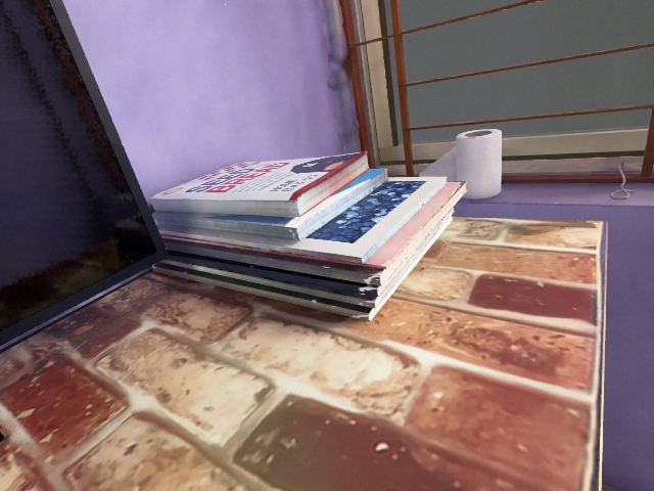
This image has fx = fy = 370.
How far from the camera would you say the magazine at pixel x=376, y=222 is in inches? Answer: 12.7in
how far away is the surface at x=75, y=5 from the camera in this shot
Give it in inches. Answer: 14.6in
How distant is the paperback at pixel x=306, y=181 from the magazine at pixel x=376, y=222 in inches? Answer: 3.3in
What's nearer the camera in this picture, the paperback at pixel x=306, y=181 or the dark book at pixel x=357, y=285? Answer: the dark book
If I'm looking through this camera, how far away is the surface at x=243, y=261 in inches? Answer: 13.8in
